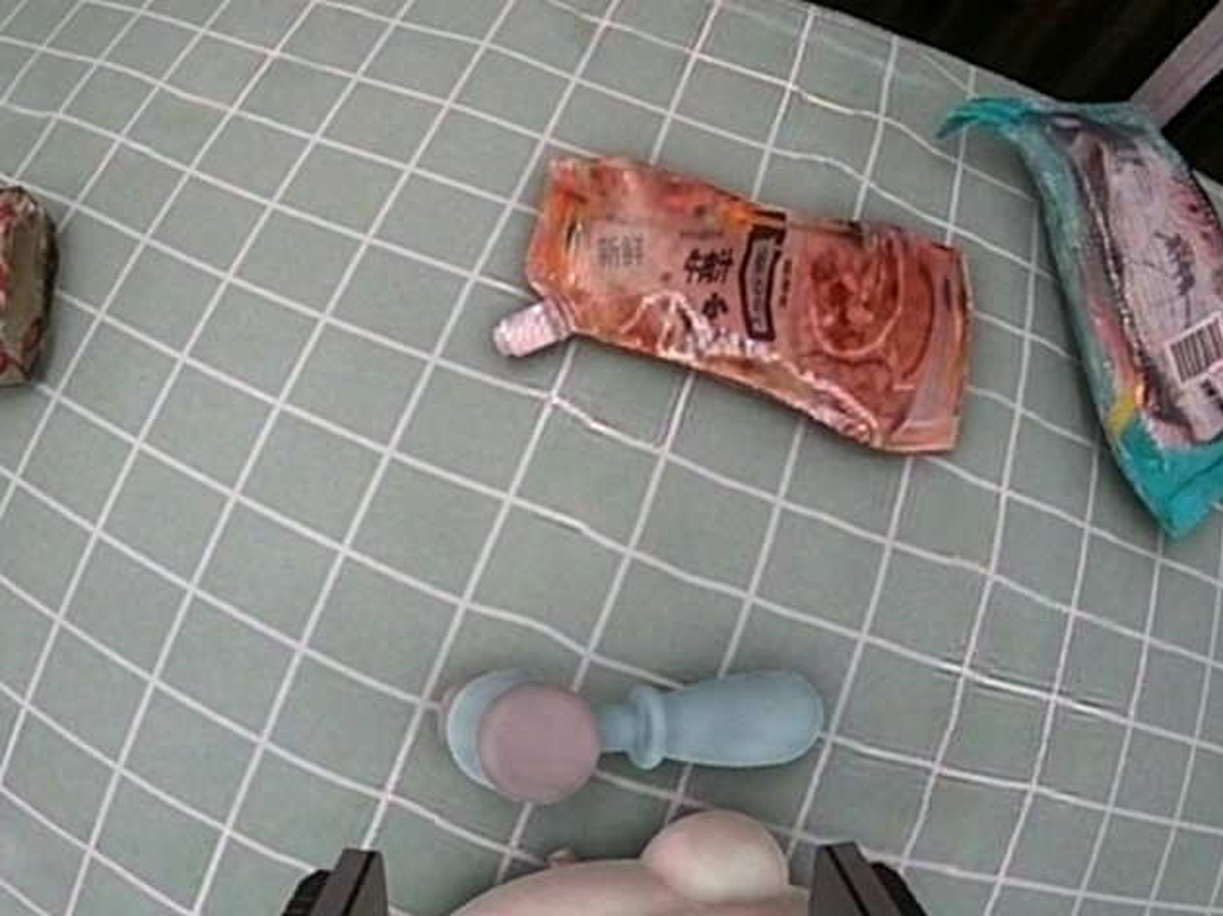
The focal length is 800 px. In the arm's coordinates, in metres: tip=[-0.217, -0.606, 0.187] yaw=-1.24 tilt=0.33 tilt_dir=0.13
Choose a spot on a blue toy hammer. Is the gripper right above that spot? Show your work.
Blue toy hammer: at (560, 732)
Where the gripper would land: (565, 786)
Offset right in the picture ≈ -0.006 m
Offset up in the picture ≈ 0.026 m
Picture right, in the arm's axes = (cos(yaw), sin(yaw)) = (cos(-1.24), sin(-1.24)) = (0.325, -0.946)
Picture up, in the arm's axes = (-sin(yaw), cos(yaw)) = (0.946, 0.325)
Move = offset right · picture right + offset up · picture up = -0.006 · (0.325, -0.946) + 0.026 · (0.946, 0.325) = (0.023, 0.014) m
Goal = tip + move = (-0.217, -0.606) + (0.023, 0.014) = (-0.194, -0.592) m
Length of the move = √(0.023² + 0.014²) = 0.027 m
Lined up (within 0.02 m)? 0.027 ≥ 0.02, so no
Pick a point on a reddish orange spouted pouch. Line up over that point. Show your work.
Reddish orange spouted pouch: at (727, 303)
Where the gripper would land: (565, 786)
Offset right in the picture ≈ 0.060 m
Offset up in the picture ≈ 0.174 m
Picture right, in the arm's axes = (cos(yaw), sin(yaw)) = (cos(-1.24), sin(-1.24)) = (0.325, -0.946)
Picture up, in the arm's axes = (-sin(yaw), cos(yaw)) = (0.946, 0.325)
Move = offset right · picture right + offset up · picture up = 0.060 · (0.325, -0.946) + 0.174 · (0.946, 0.325) = (0.184, 0.000) m
Goal = tip + move = (-0.217, -0.606) + (0.184, 0.000) = (-0.033, -0.606) m
Length of the move = √(0.184² + 0.000²) = 0.184 m
Lined up already (within 0.02 m)? 0.184 ≥ 0.02, so no
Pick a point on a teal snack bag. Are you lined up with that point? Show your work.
Teal snack bag: at (1111, 214)
Where the gripper would land: (565, 786)
Offset right in the picture ≈ 0.253 m
Offset up in the picture ≈ 0.223 m
Picture right, in the arm's axes = (cos(yaw), sin(yaw)) = (cos(-1.24), sin(-1.24)) = (0.325, -0.946)
Picture up, in the arm's axes = (-sin(yaw), cos(yaw)) = (0.946, 0.325)
Move = offset right · picture right + offset up · picture up = 0.253 · (0.325, -0.946) + 0.223 · (0.946, 0.325) = (0.293, -0.167) m
Goal = tip + move = (-0.217, -0.606) + (0.293, -0.167) = (0.076, -0.773) m
Length of the move = √(0.293² + (-0.167)²) = 0.337 m
Lined up (within 0.02 m)? 0.337 ≥ 0.02, so no
